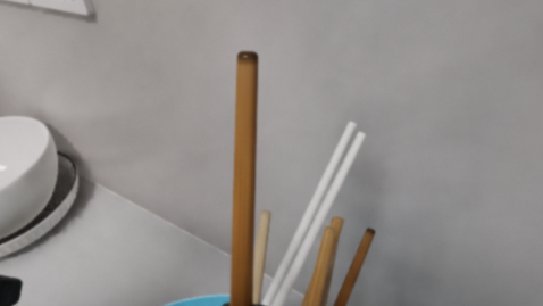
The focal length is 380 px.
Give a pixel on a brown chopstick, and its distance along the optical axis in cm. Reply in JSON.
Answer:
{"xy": [242, 302], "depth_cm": 8.2}

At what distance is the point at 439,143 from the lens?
200mm

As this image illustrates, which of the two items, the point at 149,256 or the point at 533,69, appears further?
the point at 149,256

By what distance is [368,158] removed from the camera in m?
0.230

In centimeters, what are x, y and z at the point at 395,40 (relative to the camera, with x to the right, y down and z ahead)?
(5.8, -5.2, 18.3)

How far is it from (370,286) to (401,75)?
0.178 m

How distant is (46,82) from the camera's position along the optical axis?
426 mm

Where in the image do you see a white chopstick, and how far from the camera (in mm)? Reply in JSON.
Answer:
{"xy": [267, 298], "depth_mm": 201}

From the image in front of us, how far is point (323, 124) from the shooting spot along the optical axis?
235mm

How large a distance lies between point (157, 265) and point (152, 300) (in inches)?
1.65

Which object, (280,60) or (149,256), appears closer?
(280,60)

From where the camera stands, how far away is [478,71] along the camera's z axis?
0.560 ft

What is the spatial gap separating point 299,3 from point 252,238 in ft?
0.508

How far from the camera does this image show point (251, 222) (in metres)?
0.076

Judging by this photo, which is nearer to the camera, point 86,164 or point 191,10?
point 191,10

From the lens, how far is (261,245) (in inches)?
6.28

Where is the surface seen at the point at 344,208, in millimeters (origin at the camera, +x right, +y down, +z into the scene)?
(50, 39, 266)

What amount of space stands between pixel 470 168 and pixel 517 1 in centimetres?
8.1

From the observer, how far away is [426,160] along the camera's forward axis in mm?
210
